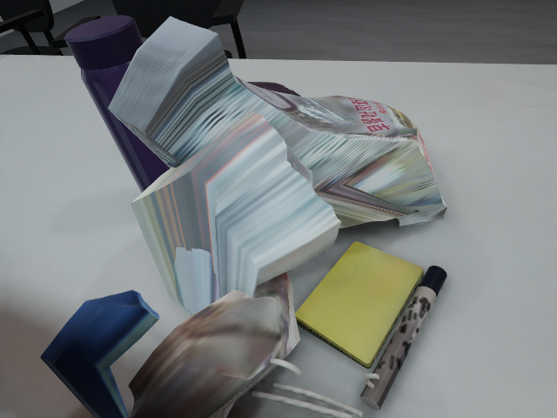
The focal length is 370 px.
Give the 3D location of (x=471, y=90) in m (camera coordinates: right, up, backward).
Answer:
(0.283, 0.175, -0.548)

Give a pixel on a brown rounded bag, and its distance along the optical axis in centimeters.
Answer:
[280,386], 21.3 centimeters

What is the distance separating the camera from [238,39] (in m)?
1.384

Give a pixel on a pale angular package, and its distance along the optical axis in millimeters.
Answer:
(228,244), 227 millimeters

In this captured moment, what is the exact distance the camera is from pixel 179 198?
0.252m

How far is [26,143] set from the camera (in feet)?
2.092

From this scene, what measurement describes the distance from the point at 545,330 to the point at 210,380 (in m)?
0.254

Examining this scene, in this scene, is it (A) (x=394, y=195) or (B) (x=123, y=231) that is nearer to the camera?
(A) (x=394, y=195)

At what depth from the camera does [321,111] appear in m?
0.312

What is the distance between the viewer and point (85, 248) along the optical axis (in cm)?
42.3

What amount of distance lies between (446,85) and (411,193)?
1.058ft

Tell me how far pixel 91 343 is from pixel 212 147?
0.129 meters

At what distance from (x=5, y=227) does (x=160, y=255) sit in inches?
12.48

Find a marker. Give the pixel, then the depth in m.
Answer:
(392,352), 0.270 m

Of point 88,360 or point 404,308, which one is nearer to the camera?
point 88,360

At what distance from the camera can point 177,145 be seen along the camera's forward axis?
10.07 inches

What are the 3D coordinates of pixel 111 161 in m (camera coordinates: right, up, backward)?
(-0.247, 0.070, -0.552)

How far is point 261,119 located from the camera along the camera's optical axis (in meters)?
0.237

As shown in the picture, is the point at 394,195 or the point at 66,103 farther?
the point at 66,103

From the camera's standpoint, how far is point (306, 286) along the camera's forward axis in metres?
0.341
